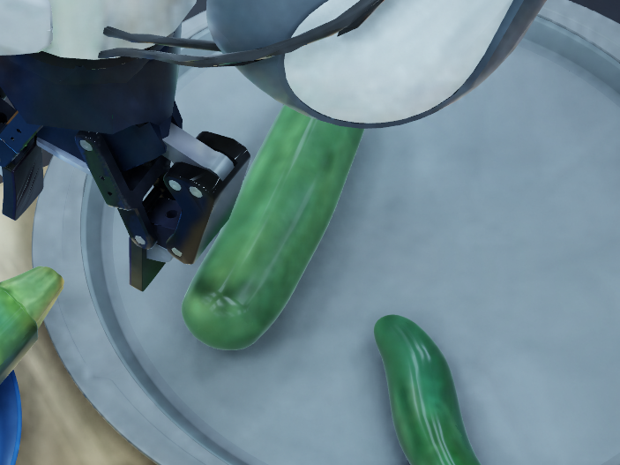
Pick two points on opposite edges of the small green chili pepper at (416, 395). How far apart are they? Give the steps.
Real span ≈ 3.0 cm
Endpoints: (389, 404), (454, 383)
Apparent span = √((454 − 389)² + (404 − 383)²) = 68 px
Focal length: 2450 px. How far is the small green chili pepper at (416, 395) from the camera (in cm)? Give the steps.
Depth = focal length × real span ÷ apparent span = 2450 × 3.0 ÷ 68 = 108.1 cm
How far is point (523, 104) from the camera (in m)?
1.211
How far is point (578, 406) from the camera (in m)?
1.105
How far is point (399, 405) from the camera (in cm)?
107.7
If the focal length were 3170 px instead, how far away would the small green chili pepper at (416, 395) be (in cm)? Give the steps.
Depth = focal length × real span ÷ apparent span = 3170 × 3.0 ÷ 68 = 139.9 cm
